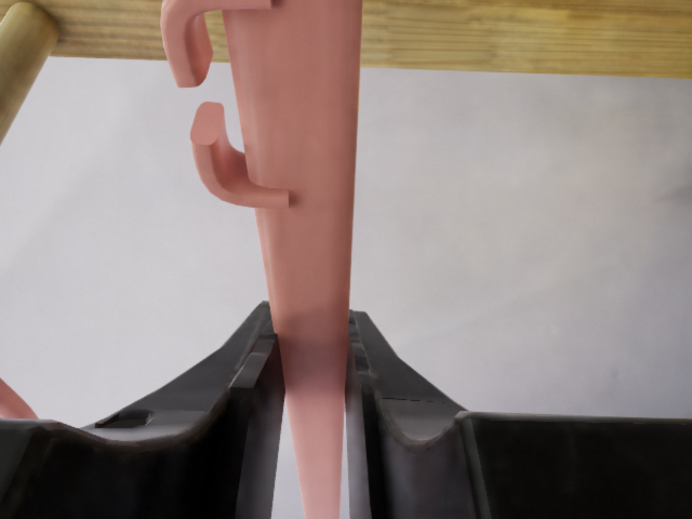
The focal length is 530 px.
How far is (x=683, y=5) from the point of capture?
1.035 feet

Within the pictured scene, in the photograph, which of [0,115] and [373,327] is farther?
[0,115]

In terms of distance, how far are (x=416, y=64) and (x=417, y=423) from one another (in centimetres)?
31.0

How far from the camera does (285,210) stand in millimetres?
86

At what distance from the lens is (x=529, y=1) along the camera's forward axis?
312 millimetres

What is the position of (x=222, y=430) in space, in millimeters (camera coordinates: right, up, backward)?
(-19, -27, -84)

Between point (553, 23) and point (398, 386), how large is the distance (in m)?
0.30

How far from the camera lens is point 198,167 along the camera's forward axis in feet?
0.25

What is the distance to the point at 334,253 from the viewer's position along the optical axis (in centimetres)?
9.5

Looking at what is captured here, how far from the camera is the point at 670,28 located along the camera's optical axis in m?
0.32

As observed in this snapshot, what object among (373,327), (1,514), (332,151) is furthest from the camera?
(373,327)

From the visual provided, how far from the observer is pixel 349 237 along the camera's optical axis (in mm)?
93

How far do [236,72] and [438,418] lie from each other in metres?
0.06

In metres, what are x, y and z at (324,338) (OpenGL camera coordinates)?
(-0.005, -0.018, -0.118)

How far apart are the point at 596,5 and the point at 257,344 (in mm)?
309

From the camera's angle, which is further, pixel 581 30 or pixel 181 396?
pixel 581 30

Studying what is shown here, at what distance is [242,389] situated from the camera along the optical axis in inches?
3.45
